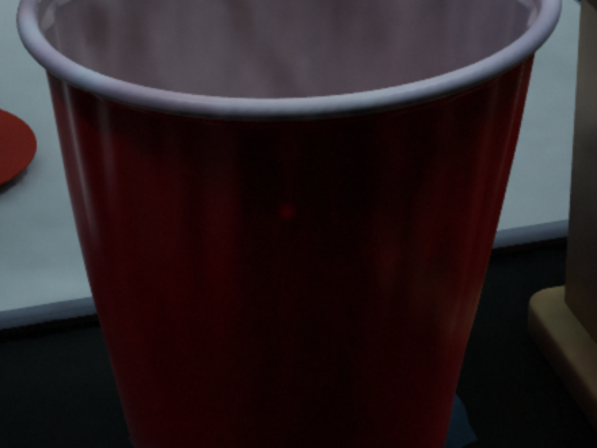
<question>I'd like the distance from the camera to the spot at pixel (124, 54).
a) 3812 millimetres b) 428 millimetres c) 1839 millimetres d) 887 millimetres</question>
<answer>b</answer>
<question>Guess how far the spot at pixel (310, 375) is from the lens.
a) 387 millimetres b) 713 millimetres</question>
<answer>a</answer>
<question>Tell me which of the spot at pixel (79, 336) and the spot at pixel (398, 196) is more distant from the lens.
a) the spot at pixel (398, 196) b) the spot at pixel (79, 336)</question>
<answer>b</answer>
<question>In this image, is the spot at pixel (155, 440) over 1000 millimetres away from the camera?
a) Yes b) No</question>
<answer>b</answer>
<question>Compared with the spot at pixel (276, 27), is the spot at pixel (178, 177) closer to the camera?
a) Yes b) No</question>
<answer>a</answer>
